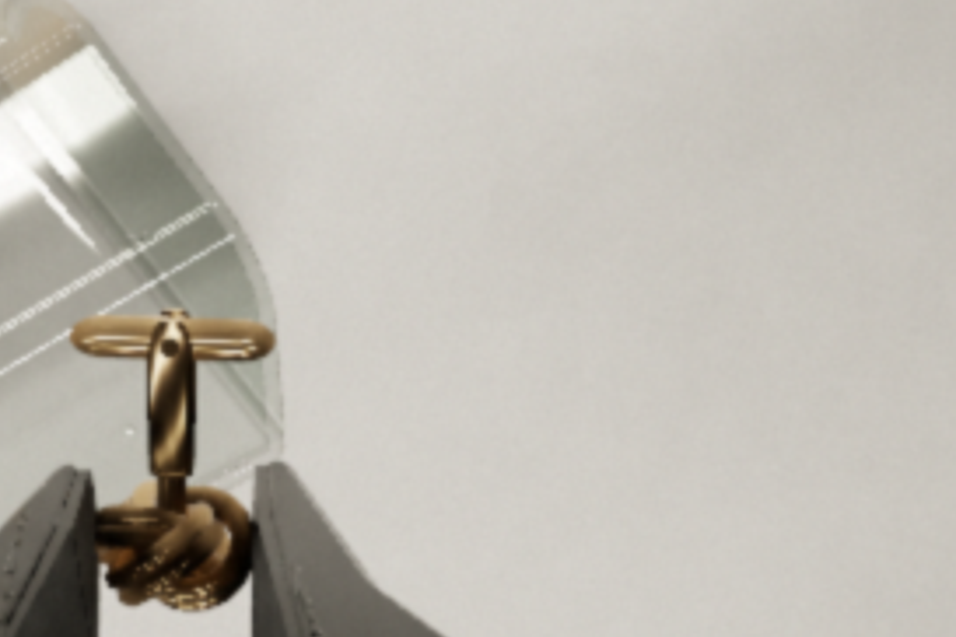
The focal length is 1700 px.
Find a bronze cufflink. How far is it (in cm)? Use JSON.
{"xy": [155, 533], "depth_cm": 14.6}
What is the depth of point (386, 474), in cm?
29.1
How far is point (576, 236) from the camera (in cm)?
26.3
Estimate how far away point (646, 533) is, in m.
0.300
